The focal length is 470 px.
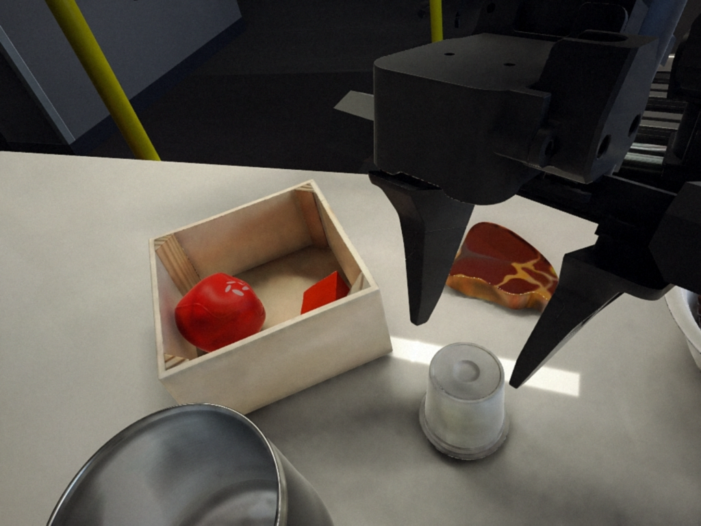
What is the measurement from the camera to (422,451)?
263 millimetres

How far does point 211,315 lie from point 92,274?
0.681 feet

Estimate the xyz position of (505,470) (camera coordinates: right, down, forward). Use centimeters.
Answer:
(8.3, 11.1, 24.8)

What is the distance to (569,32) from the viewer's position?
14.8 centimetres

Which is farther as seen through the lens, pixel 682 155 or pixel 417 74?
pixel 682 155

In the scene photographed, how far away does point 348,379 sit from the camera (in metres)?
0.304

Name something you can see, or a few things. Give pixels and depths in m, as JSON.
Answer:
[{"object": "small white container", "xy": [458, 394], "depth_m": 0.229}]

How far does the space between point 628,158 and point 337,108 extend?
41.8 cm

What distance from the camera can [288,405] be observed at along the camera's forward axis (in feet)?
0.979

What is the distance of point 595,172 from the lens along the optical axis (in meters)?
0.113

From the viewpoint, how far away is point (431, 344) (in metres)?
0.312

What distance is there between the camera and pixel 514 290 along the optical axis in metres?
0.316

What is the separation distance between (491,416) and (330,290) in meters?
0.126

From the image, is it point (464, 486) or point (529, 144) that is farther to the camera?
point (464, 486)

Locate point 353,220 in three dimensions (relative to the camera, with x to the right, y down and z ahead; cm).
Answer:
(0.3, -3.8, 42.0)

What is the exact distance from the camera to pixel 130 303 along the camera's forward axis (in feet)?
1.295

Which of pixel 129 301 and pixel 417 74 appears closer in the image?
pixel 417 74

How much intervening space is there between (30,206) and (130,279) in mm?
234
